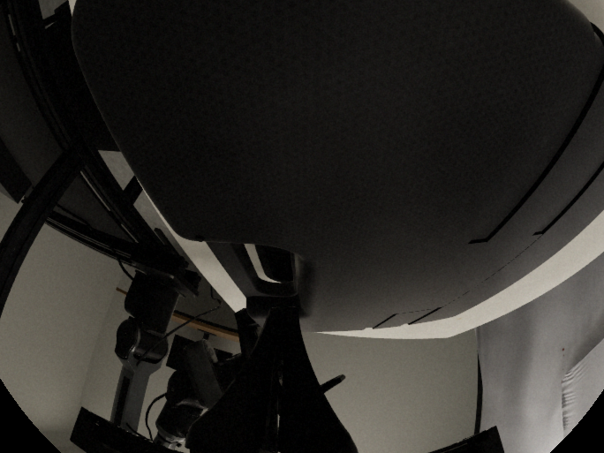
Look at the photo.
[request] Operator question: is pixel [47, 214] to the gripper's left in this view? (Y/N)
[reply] Y.
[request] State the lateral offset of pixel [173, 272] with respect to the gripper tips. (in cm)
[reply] 21.6 centimeters left, roughly.
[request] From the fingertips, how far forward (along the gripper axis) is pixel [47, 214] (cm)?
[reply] 8.0 centimeters.
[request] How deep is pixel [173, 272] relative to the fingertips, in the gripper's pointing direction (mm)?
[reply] I'd say 193 millimeters.
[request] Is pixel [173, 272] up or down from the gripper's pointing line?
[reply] Shift down.
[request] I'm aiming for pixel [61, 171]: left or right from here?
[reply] I'm going with left.
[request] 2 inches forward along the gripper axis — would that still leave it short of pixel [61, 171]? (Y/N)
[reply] Y.
